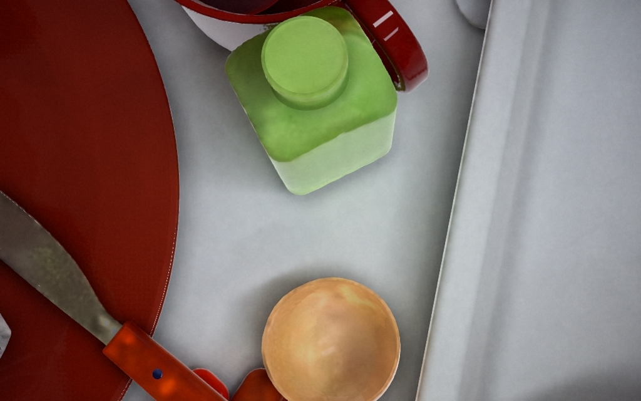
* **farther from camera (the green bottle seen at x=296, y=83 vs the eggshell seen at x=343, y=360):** the eggshell
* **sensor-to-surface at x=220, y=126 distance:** 44.6 centimeters
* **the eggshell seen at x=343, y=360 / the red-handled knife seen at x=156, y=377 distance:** 6.8 centimeters
